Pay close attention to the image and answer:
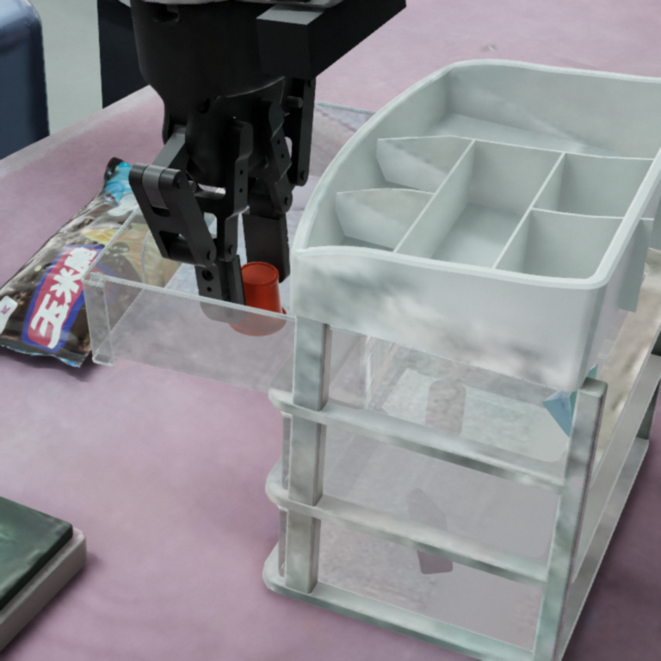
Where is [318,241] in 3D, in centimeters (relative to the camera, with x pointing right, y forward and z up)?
(-0.6, 79.8, 4.2)

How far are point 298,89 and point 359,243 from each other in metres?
0.088

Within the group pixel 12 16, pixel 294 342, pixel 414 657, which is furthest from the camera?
pixel 12 16

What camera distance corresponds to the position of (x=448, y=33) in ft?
4.727

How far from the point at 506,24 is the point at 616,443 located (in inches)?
25.63

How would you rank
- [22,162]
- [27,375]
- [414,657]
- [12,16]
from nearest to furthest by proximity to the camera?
[414,657] → [27,375] → [22,162] → [12,16]

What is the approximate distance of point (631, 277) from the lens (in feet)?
2.545

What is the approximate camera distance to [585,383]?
2.443ft

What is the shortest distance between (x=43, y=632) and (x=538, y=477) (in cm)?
27.3

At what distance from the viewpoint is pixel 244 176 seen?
79.9 centimetres

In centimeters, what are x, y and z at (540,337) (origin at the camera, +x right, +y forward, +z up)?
(9.2, 73.4, -0.3)

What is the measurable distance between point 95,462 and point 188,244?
9.16 inches

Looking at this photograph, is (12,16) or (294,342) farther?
(12,16)

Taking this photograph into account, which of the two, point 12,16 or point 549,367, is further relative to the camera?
point 12,16

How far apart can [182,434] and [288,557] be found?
15.1cm

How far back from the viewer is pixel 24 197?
3.948ft

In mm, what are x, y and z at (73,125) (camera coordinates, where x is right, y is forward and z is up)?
(-198, 1291, 158)

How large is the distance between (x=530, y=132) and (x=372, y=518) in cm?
23.5

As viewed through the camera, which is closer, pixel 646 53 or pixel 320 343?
pixel 320 343

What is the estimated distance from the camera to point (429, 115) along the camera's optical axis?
0.914m

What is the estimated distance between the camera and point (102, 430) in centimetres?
99.5

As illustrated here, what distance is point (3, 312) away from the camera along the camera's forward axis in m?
1.065

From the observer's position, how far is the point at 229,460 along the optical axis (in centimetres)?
97.8
